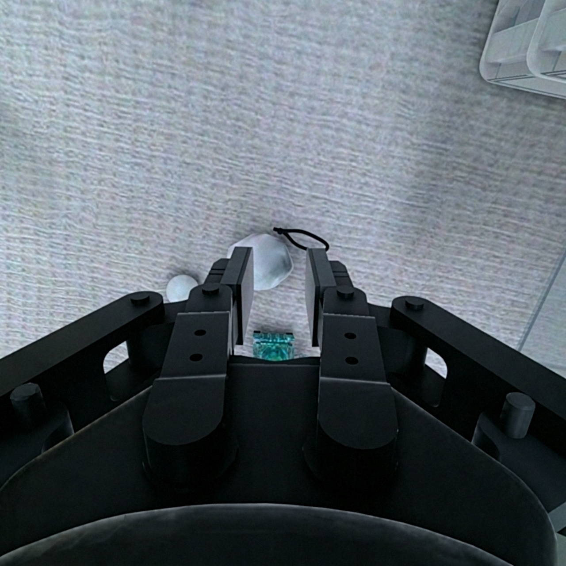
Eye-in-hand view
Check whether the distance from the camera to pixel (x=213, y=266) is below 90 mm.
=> No.
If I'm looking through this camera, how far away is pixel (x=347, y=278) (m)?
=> 0.138 m from the camera.
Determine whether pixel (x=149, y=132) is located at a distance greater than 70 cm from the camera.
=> No.
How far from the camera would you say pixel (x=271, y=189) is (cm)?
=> Estimated at 29.0 cm.
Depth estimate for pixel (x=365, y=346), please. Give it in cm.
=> The depth is 8.4 cm.
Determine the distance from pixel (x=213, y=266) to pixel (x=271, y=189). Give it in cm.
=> Somewhere around 15.8 cm.
